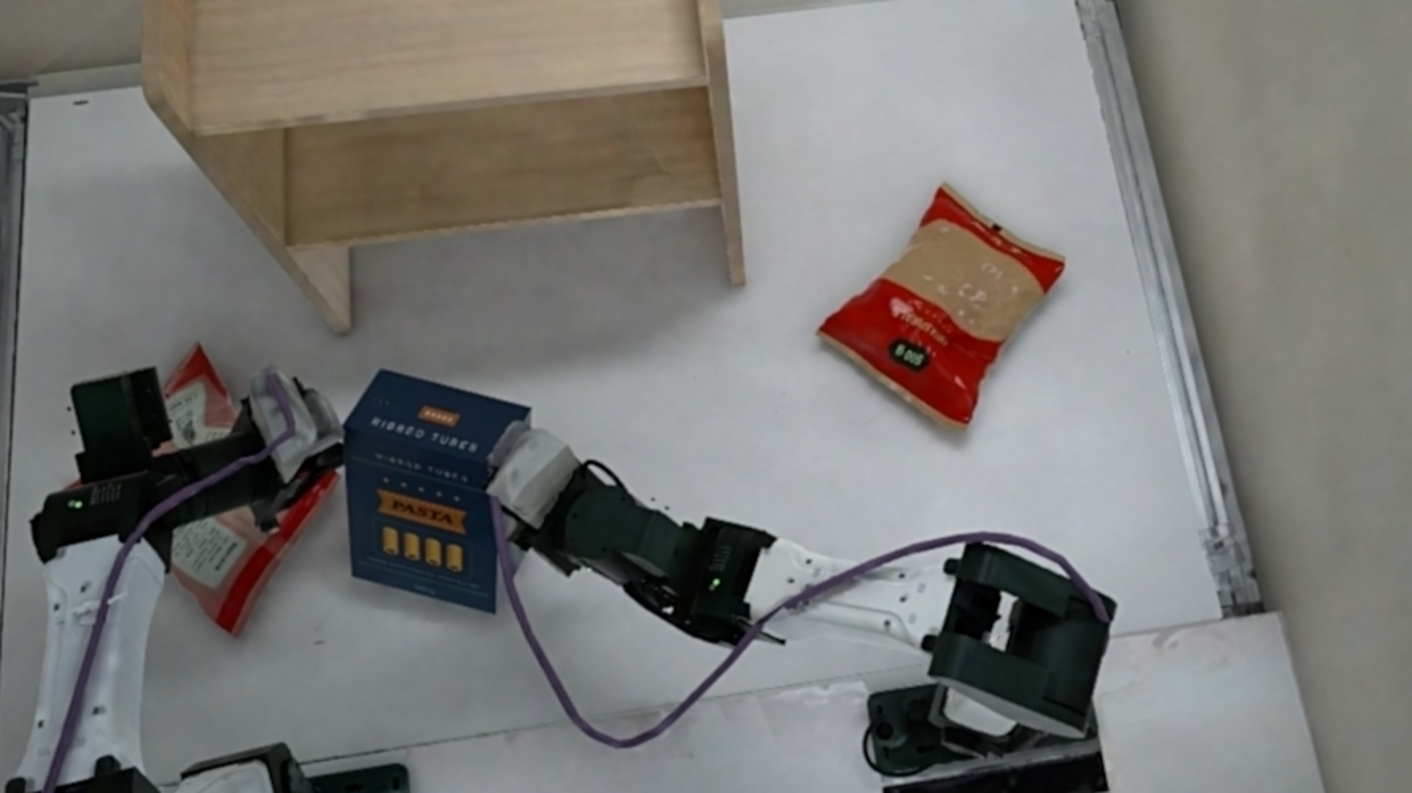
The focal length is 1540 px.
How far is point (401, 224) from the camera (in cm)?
131.6
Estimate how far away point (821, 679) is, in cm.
138.9
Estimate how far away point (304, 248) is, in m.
1.312
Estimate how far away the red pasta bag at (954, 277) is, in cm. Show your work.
Physical size ≈ 20.1 cm
Endpoints: (887, 385), (992, 219)
Apparent size = √((992 − 887)² + (385 − 219)²) = 196 px
Distance = focal length × physical size / apparent size = 1540 × 20.1 / 196 = 157.9 cm
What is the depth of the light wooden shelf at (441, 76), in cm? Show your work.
Physical size ≈ 39.9 cm
Endpoints: (146, 101), (726, 52)
Apparent size = √((726 − 146)² + (101 − 52)²) = 582 px
Distance = focal length × physical size / apparent size = 1540 × 39.9 / 582 = 105.6 cm
